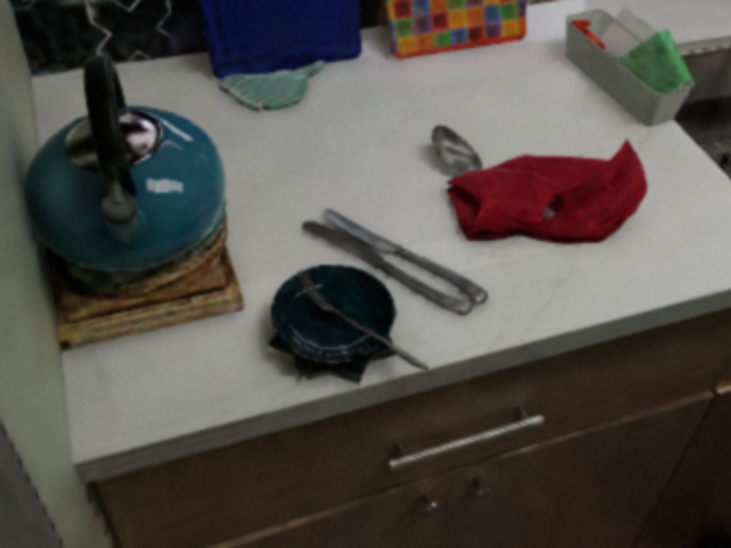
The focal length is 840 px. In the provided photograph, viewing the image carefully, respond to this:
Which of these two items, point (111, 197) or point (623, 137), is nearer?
point (111, 197)

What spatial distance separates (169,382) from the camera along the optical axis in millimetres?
861

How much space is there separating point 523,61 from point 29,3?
2.329 ft

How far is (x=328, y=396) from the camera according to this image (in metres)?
0.85

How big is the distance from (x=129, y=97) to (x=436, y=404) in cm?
61.5

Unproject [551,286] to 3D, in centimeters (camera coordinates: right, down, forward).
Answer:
(21.4, 1.3, 96.2)

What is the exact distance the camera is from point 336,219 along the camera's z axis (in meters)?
1.02

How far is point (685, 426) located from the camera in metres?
1.22

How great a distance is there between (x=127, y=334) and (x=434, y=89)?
1.913ft

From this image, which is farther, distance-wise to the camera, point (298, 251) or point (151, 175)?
point (298, 251)

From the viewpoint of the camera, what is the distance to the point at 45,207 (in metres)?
0.84

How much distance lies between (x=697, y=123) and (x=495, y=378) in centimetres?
78.9

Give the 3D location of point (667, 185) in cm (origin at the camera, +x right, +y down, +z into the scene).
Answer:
(39.7, -11.6, 108.8)

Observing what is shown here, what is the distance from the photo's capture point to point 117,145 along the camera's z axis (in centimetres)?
78.2

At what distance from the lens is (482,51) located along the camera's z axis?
1295 millimetres

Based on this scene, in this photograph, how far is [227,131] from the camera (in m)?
1.14

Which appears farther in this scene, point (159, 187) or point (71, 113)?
point (71, 113)
